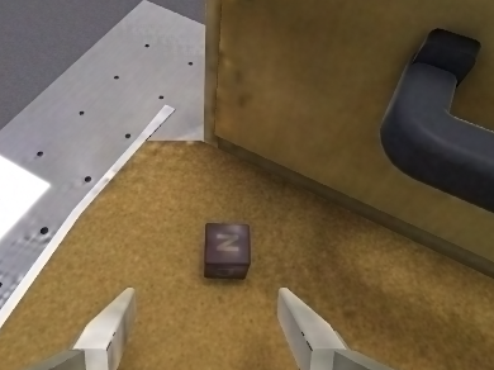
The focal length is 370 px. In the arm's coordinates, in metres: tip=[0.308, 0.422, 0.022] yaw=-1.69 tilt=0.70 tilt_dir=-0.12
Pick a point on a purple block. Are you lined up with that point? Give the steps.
Purple block: at (232, 250)
Where the gripper would land if lowered straight down: (205, 328)
Error right in the picture ≈ 0.019 m
Error up in the picture ≈ 0.047 m
Picture right, in the arm's axes = (cos(yaw), sin(yaw)) = (cos(-1.69), sin(-1.69)) = (-0.119, -0.993)
Picture up, in the arm's axes = (-sin(yaw), cos(yaw)) = (0.993, -0.119)
Move = error right × picture right + error up × picture up = 0.019 × (-0.119, -0.993) + 0.047 × (0.993, -0.119) = (0.044, -0.024) m
Target = tip + move = (0.308, 0.422) + (0.044, -0.024) = (0.352, 0.398) m
Length of the move = √(0.044² + (-0.024)²) = 0.050 m
Lined up (within 0.02 m)? 0.050 ≥ 0.02, so no
